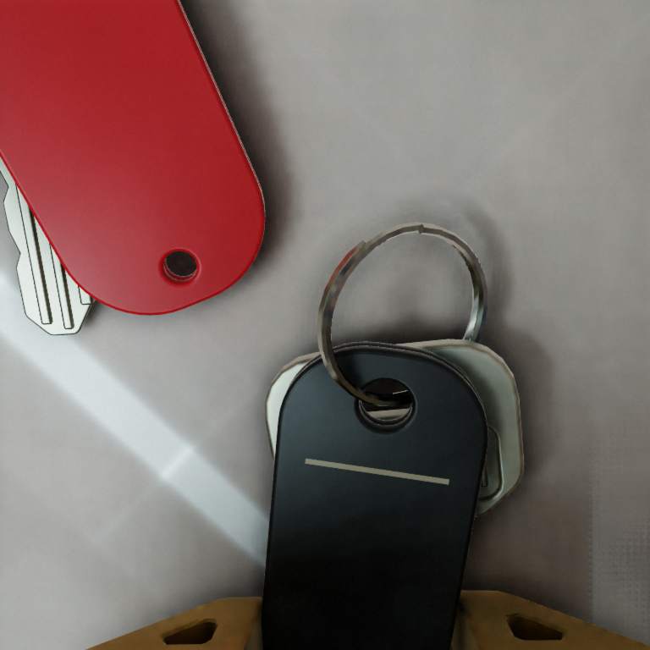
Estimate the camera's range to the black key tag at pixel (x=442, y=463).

About 7.6 cm from the camera.

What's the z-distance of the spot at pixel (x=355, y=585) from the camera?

I'd say 8.1 cm.

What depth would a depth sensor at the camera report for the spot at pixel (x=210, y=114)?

I'd estimate 7.1 cm.

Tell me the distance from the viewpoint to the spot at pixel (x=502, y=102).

Its depth is about 7.6 cm.

